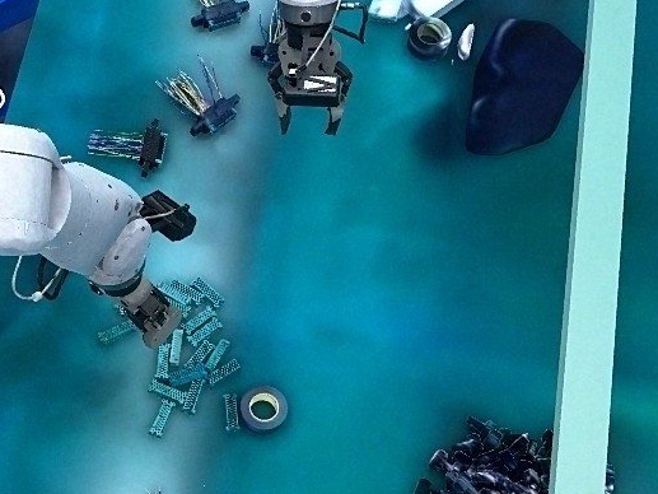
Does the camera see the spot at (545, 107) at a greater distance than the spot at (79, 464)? Yes
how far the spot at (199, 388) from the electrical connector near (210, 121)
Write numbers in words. Forty-one centimetres
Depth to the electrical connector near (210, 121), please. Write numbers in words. Two hundred twelve centimetres
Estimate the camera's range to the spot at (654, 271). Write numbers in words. Two hundred twelve centimetres
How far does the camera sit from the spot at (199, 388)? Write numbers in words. One hundred ninety-three centimetres
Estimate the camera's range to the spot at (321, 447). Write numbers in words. One hundred ninety-two centimetres
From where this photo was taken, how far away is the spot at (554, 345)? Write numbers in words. Two hundred four centimetres
